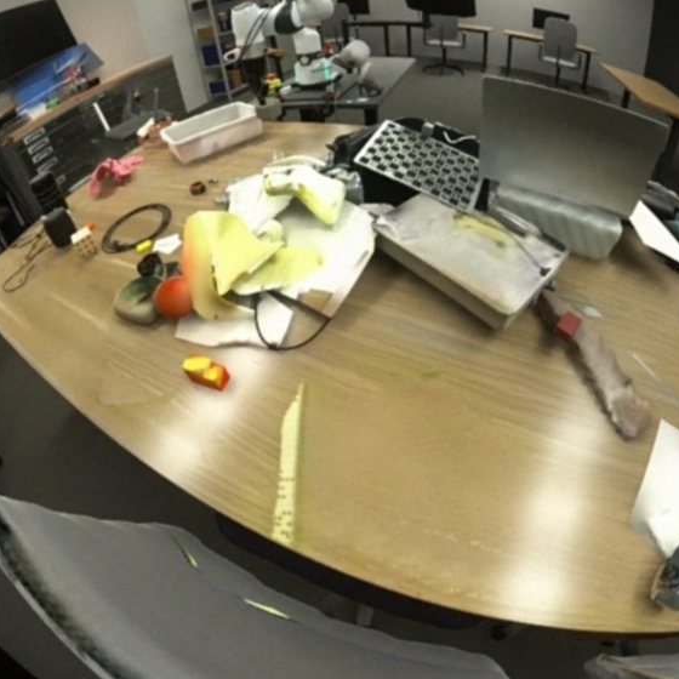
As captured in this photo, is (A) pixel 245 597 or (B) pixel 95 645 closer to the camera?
(B) pixel 95 645

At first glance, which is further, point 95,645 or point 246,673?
point 246,673

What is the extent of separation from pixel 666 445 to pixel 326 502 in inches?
20.39

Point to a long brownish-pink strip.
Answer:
[593,363]

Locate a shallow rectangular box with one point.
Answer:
(498, 278)

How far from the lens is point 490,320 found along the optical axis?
52.8 centimetres

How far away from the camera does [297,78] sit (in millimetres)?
1315

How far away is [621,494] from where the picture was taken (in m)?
0.379

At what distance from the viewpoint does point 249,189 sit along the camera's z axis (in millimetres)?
784

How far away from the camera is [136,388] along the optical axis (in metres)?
0.552

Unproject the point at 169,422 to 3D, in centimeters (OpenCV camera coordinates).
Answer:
(-25.5, 13.1, 51.2)

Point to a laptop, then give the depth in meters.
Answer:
(525,126), 0.522 meters

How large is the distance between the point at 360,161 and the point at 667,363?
0.722 m

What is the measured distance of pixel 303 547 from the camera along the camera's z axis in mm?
398

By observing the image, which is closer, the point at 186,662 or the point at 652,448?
the point at 186,662

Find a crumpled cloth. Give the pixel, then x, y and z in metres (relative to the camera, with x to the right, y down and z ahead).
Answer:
(307, 181), at (-0.063, -0.316, 0.691)

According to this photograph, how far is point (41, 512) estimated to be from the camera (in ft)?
0.734

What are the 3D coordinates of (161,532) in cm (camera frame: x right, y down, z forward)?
(-22.8, 26.1, 40.5)

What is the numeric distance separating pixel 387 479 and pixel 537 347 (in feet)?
1.051

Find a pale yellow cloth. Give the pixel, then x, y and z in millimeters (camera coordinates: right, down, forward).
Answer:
(226, 249), at (-188, -148, 579)

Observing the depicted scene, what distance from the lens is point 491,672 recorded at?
285mm

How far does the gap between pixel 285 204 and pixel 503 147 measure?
46.7cm

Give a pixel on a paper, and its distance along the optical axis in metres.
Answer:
(201,332), 0.615 metres
